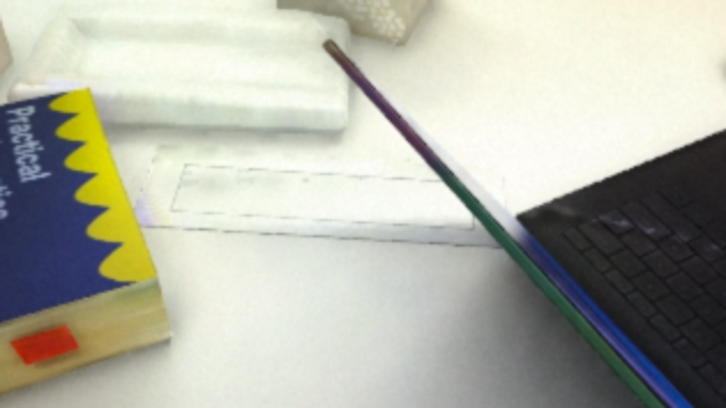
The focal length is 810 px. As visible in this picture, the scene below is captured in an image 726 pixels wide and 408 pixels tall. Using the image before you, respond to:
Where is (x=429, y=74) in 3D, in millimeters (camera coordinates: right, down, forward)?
(54, -103, 643)

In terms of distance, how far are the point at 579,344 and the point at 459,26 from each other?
1.106ft

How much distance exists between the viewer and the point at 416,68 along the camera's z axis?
0.649m

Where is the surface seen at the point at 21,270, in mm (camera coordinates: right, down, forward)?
(-171, 34, 426)

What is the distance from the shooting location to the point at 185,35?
63.2 cm

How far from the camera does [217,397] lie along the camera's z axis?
1.415 ft

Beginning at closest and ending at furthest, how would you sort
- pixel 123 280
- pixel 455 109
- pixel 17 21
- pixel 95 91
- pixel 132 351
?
pixel 123 280, pixel 132 351, pixel 95 91, pixel 455 109, pixel 17 21

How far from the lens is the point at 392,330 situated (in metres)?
0.463

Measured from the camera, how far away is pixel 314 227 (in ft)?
1.702

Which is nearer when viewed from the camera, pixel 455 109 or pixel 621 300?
pixel 621 300

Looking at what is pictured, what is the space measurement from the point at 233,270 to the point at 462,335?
142mm

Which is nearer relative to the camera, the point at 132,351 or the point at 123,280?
the point at 123,280

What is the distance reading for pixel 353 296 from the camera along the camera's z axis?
1.578ft

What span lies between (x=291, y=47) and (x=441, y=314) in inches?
10.44

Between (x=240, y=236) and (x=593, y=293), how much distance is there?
219 millimetres

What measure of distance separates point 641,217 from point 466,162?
0.419 feet

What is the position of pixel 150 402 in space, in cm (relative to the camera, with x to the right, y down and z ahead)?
(-10.9, 10.2, 42.9)

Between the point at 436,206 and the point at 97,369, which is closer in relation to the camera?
the point at 97,369

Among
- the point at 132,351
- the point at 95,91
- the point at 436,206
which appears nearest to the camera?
the point at 132,351

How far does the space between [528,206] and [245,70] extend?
0.234 metres

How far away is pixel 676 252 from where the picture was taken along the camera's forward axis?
491 millimetres

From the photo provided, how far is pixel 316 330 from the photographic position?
0.463m

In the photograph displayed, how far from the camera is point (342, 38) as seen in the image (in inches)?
25.05
